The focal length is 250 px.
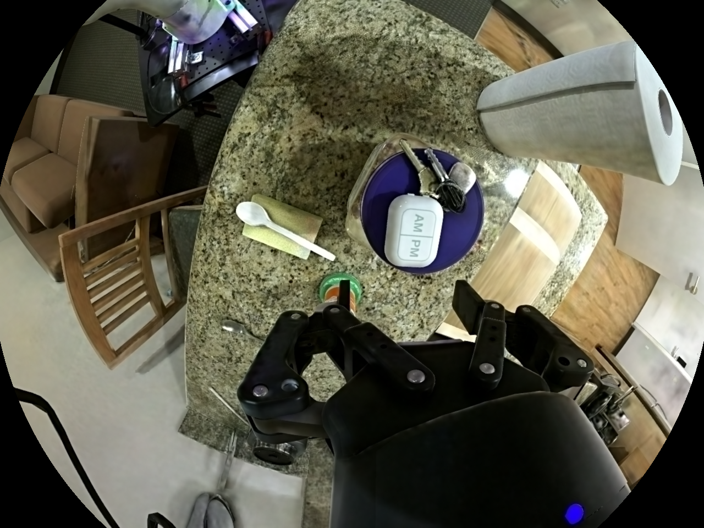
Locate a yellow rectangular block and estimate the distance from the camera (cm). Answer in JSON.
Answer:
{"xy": [291, 221], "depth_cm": 36.0}

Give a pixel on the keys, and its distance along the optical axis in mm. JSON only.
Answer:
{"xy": [463, 178], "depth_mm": 188}

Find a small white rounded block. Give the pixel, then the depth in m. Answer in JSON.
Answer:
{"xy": [411, 243], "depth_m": 0.192}

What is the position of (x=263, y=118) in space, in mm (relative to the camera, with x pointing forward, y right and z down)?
(315, -134, -220)

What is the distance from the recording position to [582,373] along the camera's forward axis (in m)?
0.06

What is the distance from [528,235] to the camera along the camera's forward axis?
0.48m

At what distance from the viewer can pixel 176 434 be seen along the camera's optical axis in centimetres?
53.0

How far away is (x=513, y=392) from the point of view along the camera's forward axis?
0.06m

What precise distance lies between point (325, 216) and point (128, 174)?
3.878 feet

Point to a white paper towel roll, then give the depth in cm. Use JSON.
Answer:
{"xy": [567, 102], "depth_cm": 13.5}

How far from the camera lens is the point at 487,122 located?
0.30m

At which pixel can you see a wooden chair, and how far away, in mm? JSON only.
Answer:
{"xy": [176, 231], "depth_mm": 724}

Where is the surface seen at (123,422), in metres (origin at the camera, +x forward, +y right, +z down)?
(0.434, -0.737, 0.512)

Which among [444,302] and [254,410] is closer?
[254,410]

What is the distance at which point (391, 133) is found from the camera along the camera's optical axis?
1.077 ft

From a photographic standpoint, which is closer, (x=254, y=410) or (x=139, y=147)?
(x=254, y=410)

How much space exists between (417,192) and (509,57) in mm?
1677

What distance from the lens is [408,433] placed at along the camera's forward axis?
40 mm

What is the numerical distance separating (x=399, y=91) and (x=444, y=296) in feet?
1.18

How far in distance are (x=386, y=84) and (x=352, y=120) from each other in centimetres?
7.7

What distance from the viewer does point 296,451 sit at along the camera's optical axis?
0.54 meters

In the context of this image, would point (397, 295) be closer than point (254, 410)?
No
